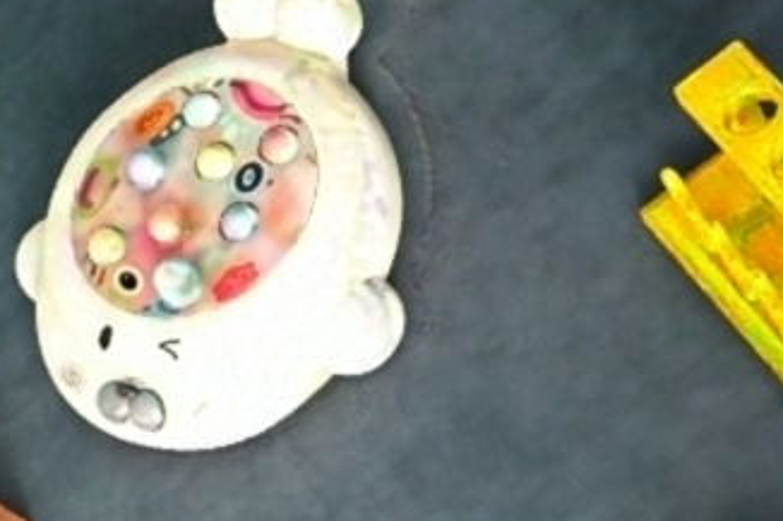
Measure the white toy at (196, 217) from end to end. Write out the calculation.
Actual size: about 21.8 cm
Endpoints: (17, 260), (398, 169)
Size in the image = sqrt((398 - 17)^2 + (260 - 169)^2) = 392 px
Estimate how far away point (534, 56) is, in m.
1.182
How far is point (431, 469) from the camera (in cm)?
110.3
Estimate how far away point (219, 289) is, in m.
1.149
